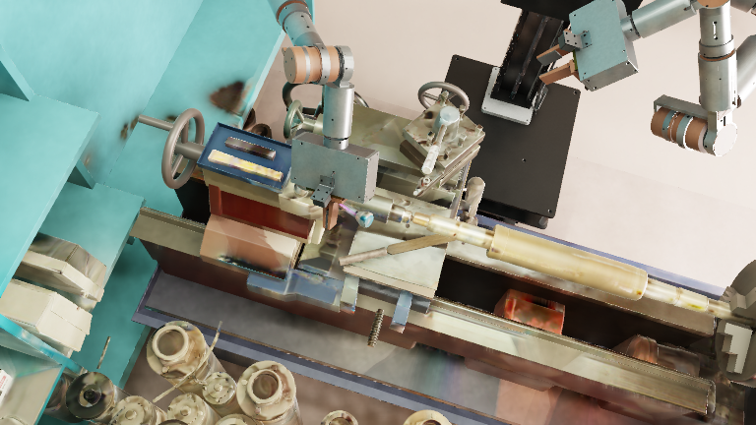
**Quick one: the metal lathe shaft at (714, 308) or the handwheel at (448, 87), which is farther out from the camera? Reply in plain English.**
Of the handwheel at (448, 87) and the metal lathe shaft at (714, 308), the one with the larger depth is the handwheel.

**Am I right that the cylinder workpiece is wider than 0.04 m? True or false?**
True

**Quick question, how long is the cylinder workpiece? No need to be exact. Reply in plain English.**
Lengthwise, the cylinder workpiece comes in at around 0.3 m.

